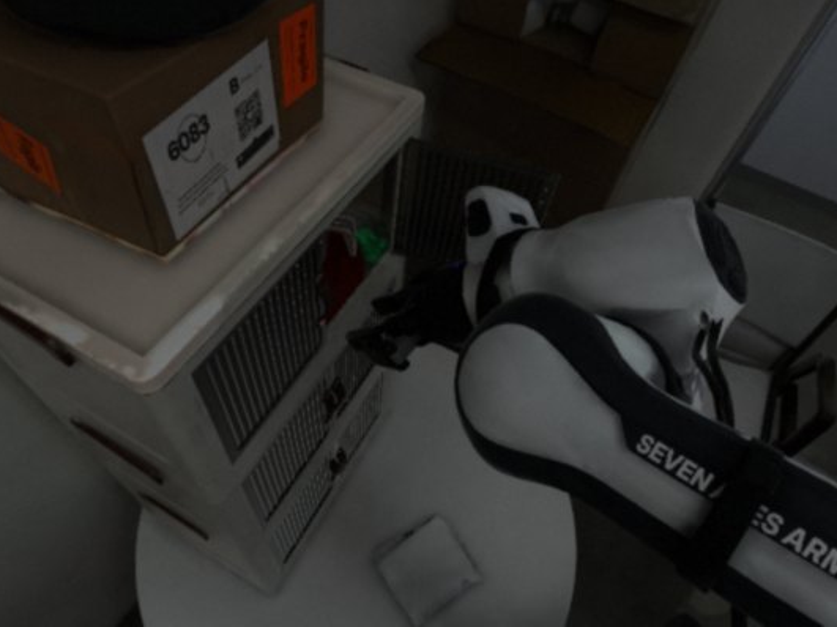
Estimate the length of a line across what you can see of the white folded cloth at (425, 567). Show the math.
Real span ≈ 17.2 cm
Endpoints: (392, 591), (463, 542)
Span in pixels = sqrt((463 - 392)^2 + (591 - 542)^2) = 86 px
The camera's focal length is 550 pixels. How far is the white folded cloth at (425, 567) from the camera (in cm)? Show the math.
Depth = focal length * real span / span in pixels = 550 * 17.2 / 86 = 110.0 cm
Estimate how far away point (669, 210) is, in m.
0.33
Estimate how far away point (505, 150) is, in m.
1.51
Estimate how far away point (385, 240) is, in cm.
83.7
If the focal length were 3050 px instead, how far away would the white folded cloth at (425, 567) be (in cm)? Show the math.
Depth = focal length * real span / span in pixels = 3050 * 17.2 / 86 = 610.0 cm
